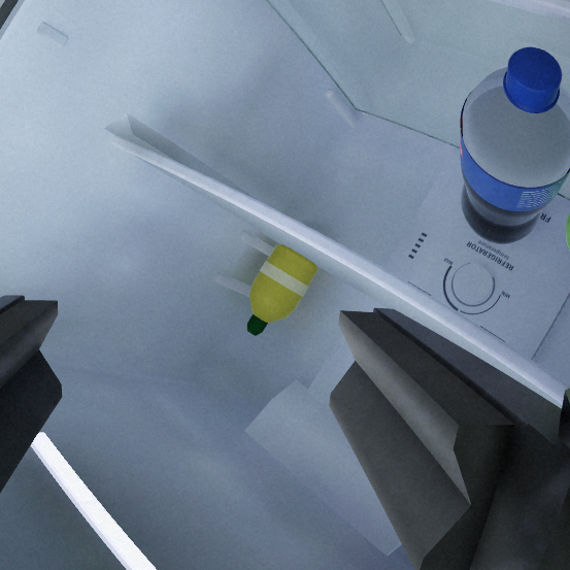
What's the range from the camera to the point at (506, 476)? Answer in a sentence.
The distance from the camera to the point at (506, 476) comes out to 5.5 cm.
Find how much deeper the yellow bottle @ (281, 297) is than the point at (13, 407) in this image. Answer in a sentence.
The depth offset of the yellow bottle @ (281, 297) relative to the point at (13, 407) is 48.3 cm.
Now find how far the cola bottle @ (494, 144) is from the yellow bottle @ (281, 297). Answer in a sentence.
The 3D distance between the yellow bottle @ (281, 297) and the cola bottle @ (494, 144) comes to 30.5 cm.
